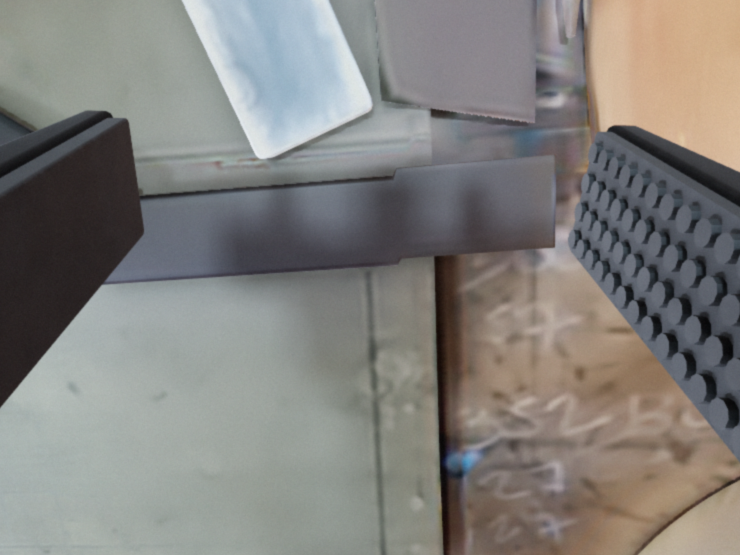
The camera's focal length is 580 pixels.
Estimate the distance from the camera to the dark straightedge bar near [422, 227]. [cm] Number only.
29.3
Give me the depth of the spot at [102, 132]. [cm] Number only.
8.2
Measure how far the spot at [235, 102] and the dark straightedge bar near [422, 227] are from each other. [cm] Number only.
10.7
